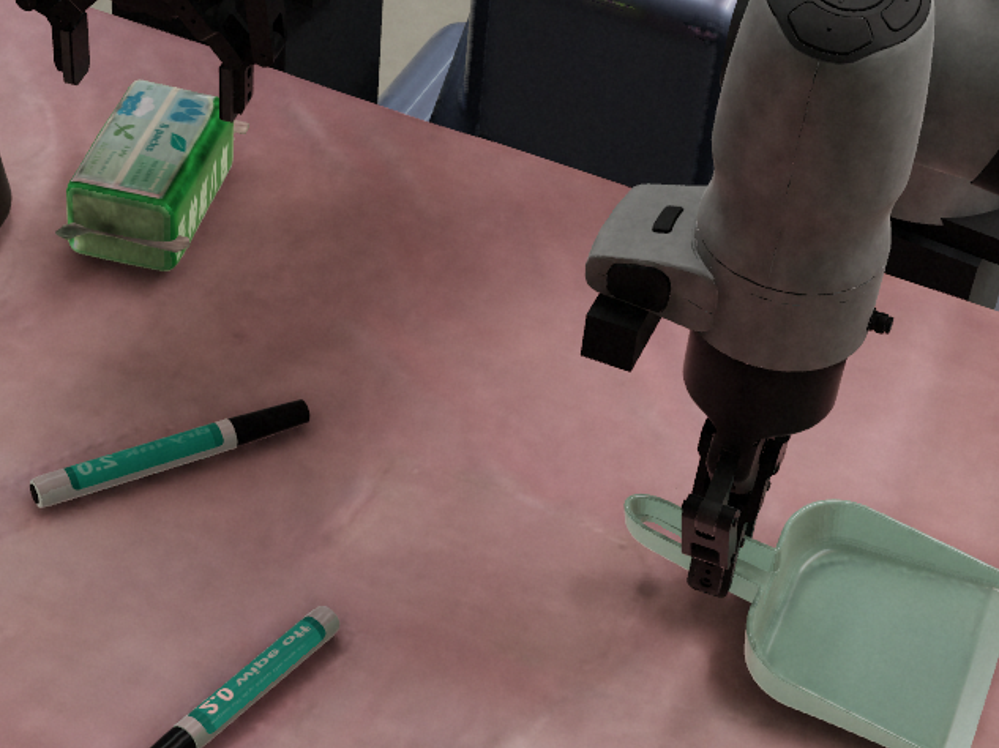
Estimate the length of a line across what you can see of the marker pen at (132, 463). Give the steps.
True size ~ 11.1 cm
Edges: (31, 494), (235, 432)
Size in the image = sqrt((235 - 31)**2 + (494 - 432)**2) = 213 px
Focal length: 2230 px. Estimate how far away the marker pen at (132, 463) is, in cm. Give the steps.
Distance = focal length * true size / size in the image = 2230 * 11.1 / 213 = 116.2 cm
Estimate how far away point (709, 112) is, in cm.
157.9
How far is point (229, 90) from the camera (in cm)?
123.9
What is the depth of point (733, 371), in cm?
101.8
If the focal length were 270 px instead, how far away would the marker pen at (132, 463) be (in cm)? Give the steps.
Distance = focal length * true size / size in the image = 270 * 11.1 / 213 = 14.1 cm
